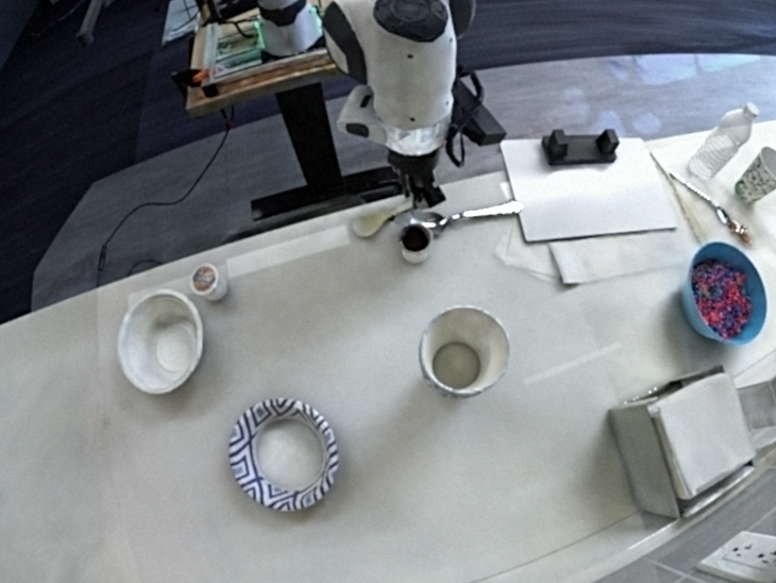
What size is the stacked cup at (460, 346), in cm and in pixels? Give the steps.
Real size ~ 8.8 cm
Opposite edges: (432, 318), (496, 381)
Size in the image = sqrt((496 - 432)**2 + (381 - 318)**2) = 90 px
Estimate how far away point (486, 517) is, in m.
0.49
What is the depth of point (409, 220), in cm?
60.3
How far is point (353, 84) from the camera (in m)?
1.93
